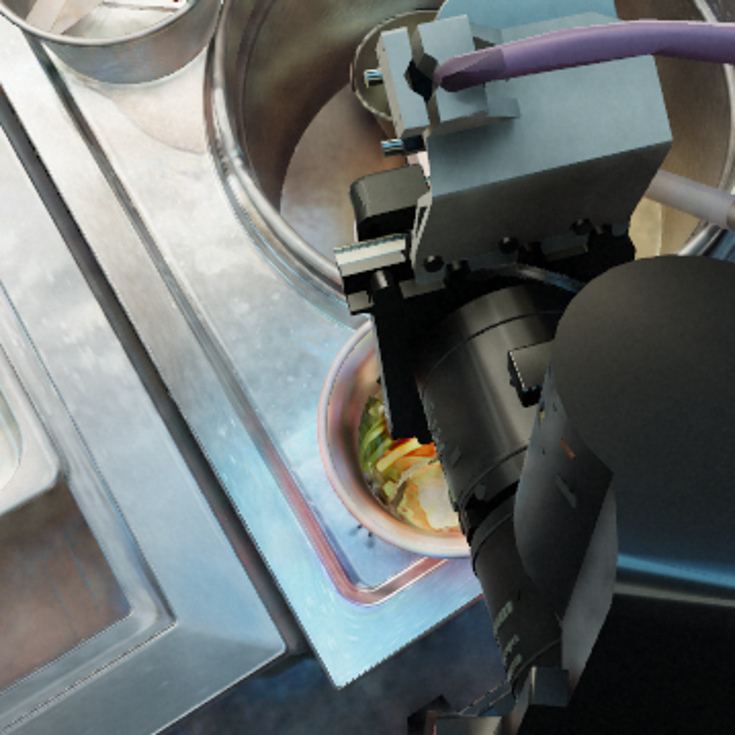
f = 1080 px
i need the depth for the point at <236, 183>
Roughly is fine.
32 inches.

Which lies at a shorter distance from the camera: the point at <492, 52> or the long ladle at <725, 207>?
The point at <492, 52> is nearer the lens.

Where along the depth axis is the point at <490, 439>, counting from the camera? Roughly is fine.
Looks like 11 inches.

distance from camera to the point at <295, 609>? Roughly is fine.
Roughly 29 inches from the viewpoint.

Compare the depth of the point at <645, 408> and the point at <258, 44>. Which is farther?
I think the point at <258, 44>.

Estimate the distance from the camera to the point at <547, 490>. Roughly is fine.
Roughly 8 inches.

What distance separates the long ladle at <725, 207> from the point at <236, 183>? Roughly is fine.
Close to 14 inches.

